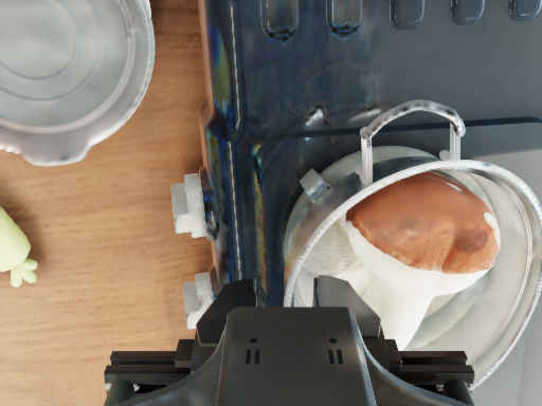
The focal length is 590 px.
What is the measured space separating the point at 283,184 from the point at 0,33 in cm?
10.9

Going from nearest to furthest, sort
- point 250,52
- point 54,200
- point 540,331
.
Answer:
point 250,52 → point 54,200 → point 540,331

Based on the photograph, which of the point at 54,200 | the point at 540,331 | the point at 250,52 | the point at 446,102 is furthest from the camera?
the point at 540,331

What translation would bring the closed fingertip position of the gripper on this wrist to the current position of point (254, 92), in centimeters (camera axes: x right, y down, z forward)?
(-1.0, -7.3, 0.9)

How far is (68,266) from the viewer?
10.77 inches

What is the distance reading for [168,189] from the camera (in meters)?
0.268

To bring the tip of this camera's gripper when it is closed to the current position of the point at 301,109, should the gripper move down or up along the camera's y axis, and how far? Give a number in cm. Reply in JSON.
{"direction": "up", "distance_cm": 6.8}

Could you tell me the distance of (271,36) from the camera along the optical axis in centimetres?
20.6

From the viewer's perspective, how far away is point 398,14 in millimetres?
209

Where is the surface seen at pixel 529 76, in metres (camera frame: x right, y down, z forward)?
(0.101, -0.049, 0.230)

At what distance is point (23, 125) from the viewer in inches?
6.75

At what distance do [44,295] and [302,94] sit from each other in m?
0.157

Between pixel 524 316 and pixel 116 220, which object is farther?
pixel 116 220

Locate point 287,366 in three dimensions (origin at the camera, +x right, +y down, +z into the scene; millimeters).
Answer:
(3, 31, 112)

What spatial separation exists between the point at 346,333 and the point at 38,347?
0.214m

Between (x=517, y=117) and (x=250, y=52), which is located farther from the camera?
(x=517, y=117)

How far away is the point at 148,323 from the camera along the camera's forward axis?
293mm

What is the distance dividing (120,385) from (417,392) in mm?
76

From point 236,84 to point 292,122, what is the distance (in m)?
0.025

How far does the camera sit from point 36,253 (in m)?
0.268

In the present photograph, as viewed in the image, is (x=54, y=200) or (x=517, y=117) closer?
(x=517, y=117)

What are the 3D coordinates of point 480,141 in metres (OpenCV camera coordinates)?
(0.083, -0.025, 0.233)

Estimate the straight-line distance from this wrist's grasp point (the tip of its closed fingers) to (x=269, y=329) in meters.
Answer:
0.081

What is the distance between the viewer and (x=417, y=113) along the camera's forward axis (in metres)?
0.227

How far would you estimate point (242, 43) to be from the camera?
0.205 metres

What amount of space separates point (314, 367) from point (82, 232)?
0.602 feet

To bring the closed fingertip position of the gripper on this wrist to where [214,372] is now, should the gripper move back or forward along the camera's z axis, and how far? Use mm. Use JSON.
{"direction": "back", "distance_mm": 68}
